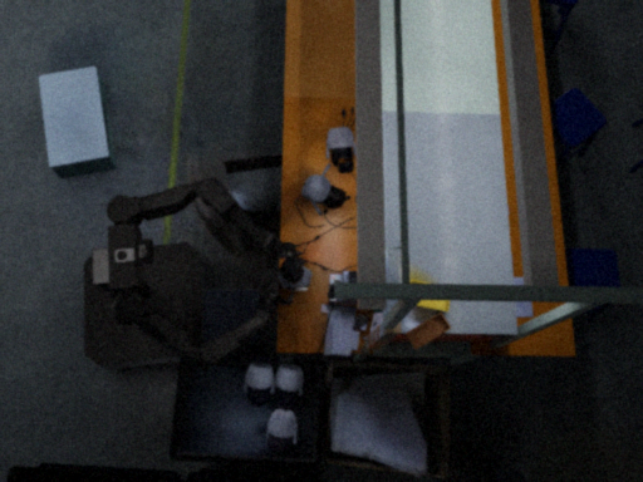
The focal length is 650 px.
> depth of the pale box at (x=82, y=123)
3.73 m
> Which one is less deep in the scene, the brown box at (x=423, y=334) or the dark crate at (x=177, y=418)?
The brown box
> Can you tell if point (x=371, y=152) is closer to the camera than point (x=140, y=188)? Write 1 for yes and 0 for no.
1
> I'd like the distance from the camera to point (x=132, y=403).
3.47 m
